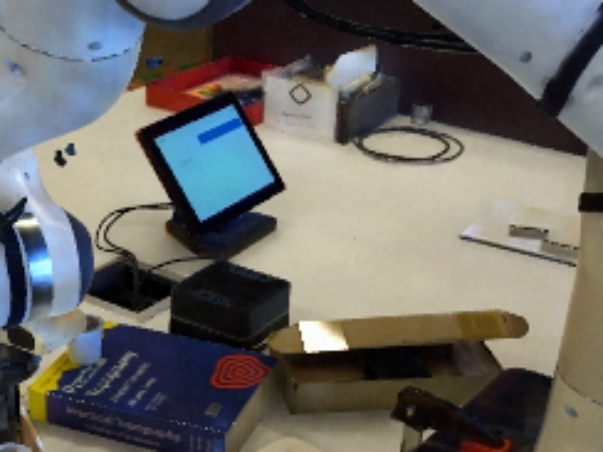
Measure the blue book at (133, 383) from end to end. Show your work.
Physical span ~ 25.5 cm
Opposite edges: (52, 363), (264, 416)
Span in the image = sqrt((264 - 52)**2 + (416 - 363)**2) = 219 px
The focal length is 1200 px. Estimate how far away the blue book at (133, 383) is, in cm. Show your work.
Depth = focal length * physical span / span in the image = 1200 * 25.5 / 219 = 139.7 cm
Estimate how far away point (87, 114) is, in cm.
85.3
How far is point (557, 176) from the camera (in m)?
2.173
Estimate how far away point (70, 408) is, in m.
1.344
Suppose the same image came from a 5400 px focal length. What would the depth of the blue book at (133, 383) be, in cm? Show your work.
Depth = focal length * physical span / span in the image = 5400 * 25.5 / 219 = 628.8 cm
